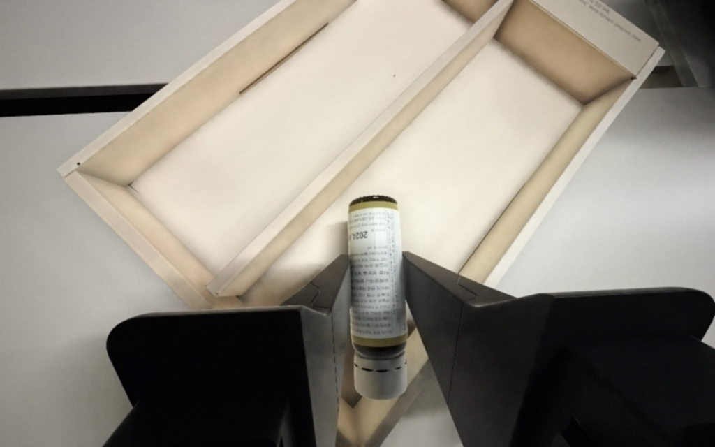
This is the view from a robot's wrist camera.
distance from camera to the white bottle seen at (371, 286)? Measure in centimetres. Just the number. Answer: 9.1
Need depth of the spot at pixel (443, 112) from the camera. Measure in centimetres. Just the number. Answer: 15.5
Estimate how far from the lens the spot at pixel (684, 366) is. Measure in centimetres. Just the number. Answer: 3.4
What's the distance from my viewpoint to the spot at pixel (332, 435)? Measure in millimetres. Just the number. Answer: 59
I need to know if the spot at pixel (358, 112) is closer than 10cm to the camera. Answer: no
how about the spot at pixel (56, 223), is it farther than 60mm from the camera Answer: yes
